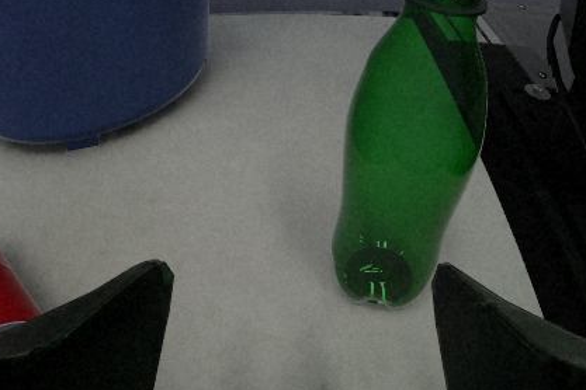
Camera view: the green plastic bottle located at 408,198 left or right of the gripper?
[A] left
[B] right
B
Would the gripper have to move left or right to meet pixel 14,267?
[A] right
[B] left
B
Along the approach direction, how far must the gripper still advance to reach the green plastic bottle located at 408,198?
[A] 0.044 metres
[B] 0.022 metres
A
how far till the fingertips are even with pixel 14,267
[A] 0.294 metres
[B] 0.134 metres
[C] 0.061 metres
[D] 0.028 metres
C
